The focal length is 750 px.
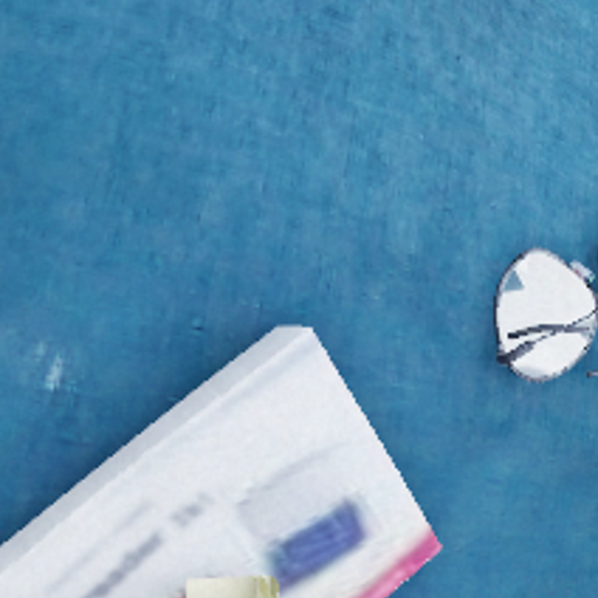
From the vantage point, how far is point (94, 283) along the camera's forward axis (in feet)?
0.69

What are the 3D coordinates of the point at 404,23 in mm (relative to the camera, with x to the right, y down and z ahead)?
(39, -102, 263)

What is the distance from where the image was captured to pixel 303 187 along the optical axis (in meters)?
0.24

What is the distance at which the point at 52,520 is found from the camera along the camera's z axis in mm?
187

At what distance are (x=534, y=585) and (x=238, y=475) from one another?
14.9 centimetres

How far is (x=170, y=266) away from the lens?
221 millimetres

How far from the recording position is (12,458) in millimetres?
197

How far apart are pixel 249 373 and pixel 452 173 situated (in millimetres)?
114

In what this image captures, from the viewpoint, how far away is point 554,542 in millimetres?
280

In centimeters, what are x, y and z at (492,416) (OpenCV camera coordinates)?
(7.2, 4.2, 26.9)

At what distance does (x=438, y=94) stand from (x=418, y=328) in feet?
0.28

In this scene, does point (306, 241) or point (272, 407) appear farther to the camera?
point (306, 241)

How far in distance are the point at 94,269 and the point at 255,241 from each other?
51 millimetres

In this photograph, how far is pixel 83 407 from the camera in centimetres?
20.7

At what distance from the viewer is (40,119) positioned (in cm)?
20.7

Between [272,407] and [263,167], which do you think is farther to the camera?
[263,167]
